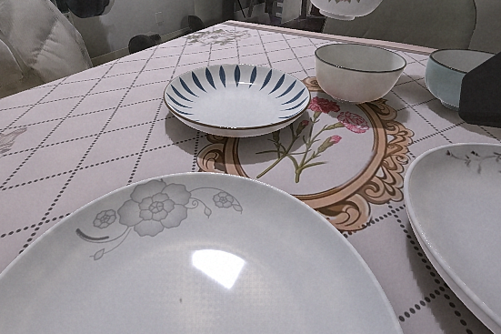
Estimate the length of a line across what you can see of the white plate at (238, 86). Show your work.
Real size ≈ 17.8 cm
Edges: (163, 100), (310, 100)
Size in the image = 310 - 163 = 147 px
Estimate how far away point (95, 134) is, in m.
0.328
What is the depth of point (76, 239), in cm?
18.4
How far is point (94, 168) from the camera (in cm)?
27.7
